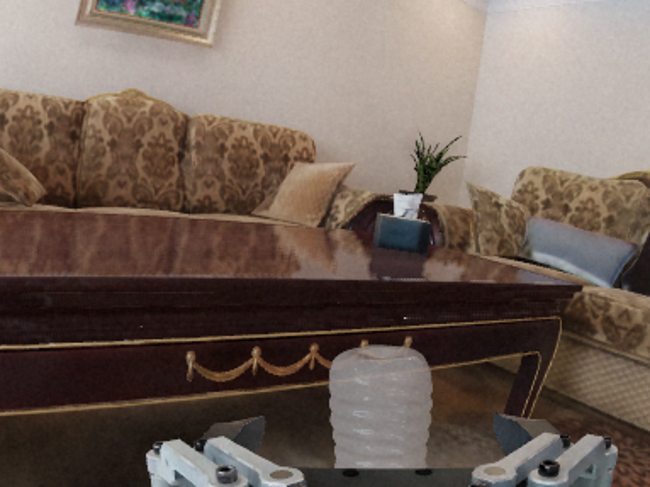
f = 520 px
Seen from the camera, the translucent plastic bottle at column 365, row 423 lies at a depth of two hundred forty-seven millimetres.
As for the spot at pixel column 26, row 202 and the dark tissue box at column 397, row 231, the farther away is the spot at pixel column 26, row 202.
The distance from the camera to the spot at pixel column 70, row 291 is six hundred six millimetres.
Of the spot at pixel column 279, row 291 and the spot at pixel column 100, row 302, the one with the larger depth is the spot at pixel column 279, row 291.
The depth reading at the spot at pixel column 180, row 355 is seven hundred forty-two millimetres.
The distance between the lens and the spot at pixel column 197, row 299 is seven hundred twenty-four millimetres.
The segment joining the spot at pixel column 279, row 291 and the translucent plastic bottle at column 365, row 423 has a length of five hundred forty-four millimetres.
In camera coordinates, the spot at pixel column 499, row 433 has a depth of one hundred ninety-six millimetres.
